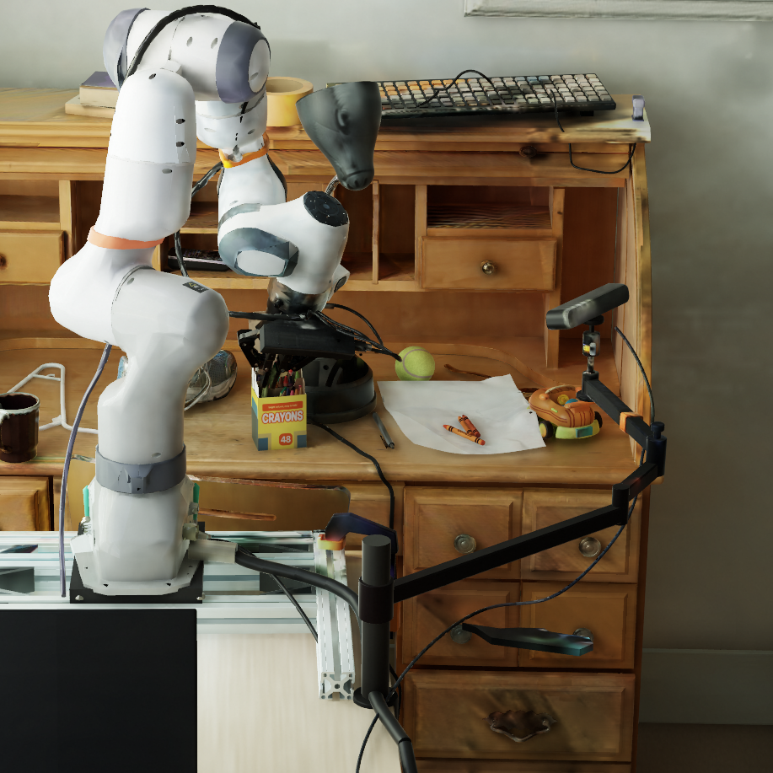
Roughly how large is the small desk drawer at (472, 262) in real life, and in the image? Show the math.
Physical size ≈ 20.9 cm
Opposite edges: (420, 262), (555, 263)
Size in pixels = sqrt((555 - 420)^2 + (263 - 262)^2) = 135 px
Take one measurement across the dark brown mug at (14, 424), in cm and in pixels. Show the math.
Physical size ≈ 10.8 cm
Opposite edges: (14, 392), (14, 463)
Size in pixels = 463 - 392 = 71 px
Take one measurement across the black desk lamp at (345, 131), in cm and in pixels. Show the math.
Physical size ≈ 15.6 cm
Opposite edges: (334, 86), (360, 189)
Size in pixels = sqrt((360 - 334)^2 + (189 - 86)^2) = 106 px
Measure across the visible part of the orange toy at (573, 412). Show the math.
Physical size ≈ 9.4 cm
Opposite edges: (535, 412), (597, 412)
Size in pixels = 597 - 535 = 62 px
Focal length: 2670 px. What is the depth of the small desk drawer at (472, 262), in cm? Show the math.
Distance = focal length * physical size / size in pixels = 2670 * 20.9 / 135 = 413.4 cm
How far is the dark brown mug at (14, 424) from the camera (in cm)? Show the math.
Distance = focal length * physical size / size in pixels = 2670 * 10.8 / 71 = 406.1 cm
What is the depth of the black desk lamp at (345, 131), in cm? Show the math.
Distance = focal length * physical size / size in pixels = 2670 * 15.6 / 106 = 392.9 cm
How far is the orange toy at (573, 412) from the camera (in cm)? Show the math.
Distance = focal length * physical size / size in pixels = 2670 * 9.4 / 62 = 404.8 cm
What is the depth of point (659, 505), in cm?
455.0
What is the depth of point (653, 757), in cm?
457.0
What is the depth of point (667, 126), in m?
4.311
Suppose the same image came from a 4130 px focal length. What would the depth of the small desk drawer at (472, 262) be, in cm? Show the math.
Distance = focal length * physical size / size in pixels = 4130 * 20.9 / 135 = 639.4 cm
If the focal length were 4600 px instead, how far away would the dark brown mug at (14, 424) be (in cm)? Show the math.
Distance = focal length * physical size / size in pixels = 4600 * 10.8 / 71 = 699.7 cm
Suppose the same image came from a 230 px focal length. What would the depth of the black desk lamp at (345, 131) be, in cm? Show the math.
Distance = focal length * physical size / size in pixels = 230 * 15.6 / 106 = 33.8 cm
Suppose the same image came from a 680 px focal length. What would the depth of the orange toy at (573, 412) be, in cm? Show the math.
Distance = focal length * physical size / size in pixels = 680 * 9.4 / 62 = 103.1 cm
